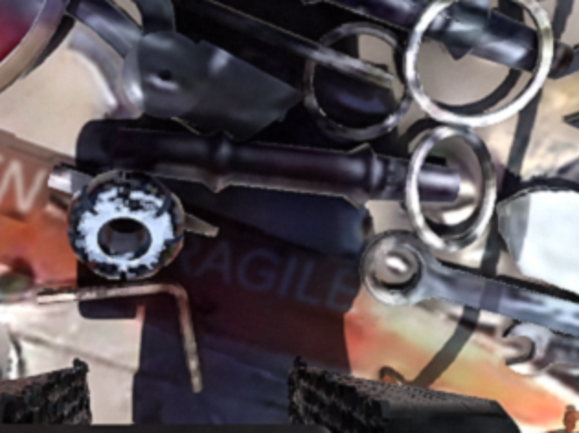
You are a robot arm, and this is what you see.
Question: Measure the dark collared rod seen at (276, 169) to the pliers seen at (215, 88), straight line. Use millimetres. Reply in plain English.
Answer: Best guess: 34 mm.

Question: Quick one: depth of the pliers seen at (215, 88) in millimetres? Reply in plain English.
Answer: Looks like 242 mm.

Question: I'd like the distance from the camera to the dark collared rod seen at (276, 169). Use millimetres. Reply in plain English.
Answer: Approximately 242 mm.

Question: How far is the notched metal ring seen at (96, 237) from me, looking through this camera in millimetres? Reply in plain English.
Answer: Roughly 231 mm from the viewpoint.

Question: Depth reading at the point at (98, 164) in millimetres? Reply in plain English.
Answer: It's 250 mm away.

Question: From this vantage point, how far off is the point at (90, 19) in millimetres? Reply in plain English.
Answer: The camera is 233 mm from the point at (90, 19).

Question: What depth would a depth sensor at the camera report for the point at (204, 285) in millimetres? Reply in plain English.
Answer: Roughly 263 mm from the viewpoint.

